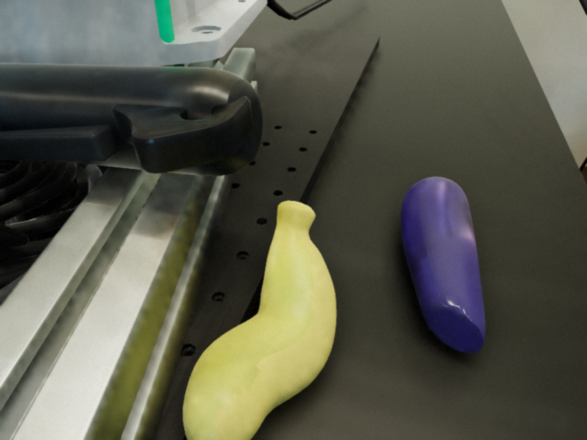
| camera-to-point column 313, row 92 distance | 33 cm. |
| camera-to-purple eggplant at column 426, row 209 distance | 18 cm. |
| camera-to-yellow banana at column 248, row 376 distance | 11 cm. |
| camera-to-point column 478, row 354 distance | 15 cm. |
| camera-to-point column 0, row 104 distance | 14 cm. |
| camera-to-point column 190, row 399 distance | 11 cm. |
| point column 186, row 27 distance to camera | 22 cm. |
